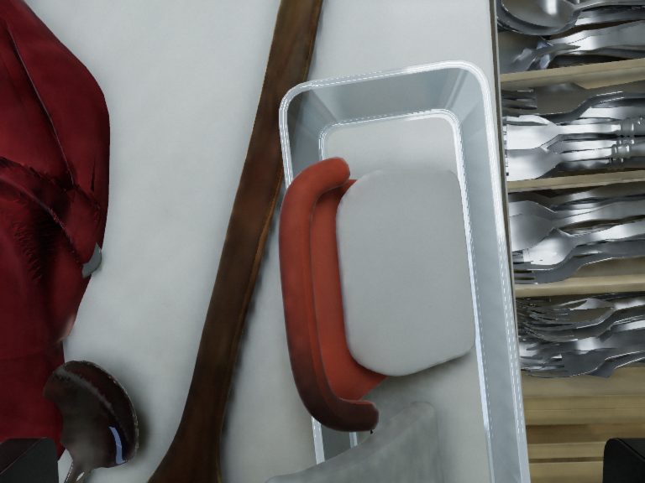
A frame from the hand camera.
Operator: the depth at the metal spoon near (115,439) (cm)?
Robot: 22.8 cm
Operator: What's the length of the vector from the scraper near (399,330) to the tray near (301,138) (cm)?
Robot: 7.0 cm
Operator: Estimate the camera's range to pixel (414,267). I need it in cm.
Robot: 18.6 cm
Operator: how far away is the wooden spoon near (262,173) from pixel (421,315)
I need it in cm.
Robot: 7.7 cm
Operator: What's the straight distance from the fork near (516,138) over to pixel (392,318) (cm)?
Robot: 22.6 cm
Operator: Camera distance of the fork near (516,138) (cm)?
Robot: 36.0 cm
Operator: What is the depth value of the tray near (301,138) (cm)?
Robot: 17.9 cm
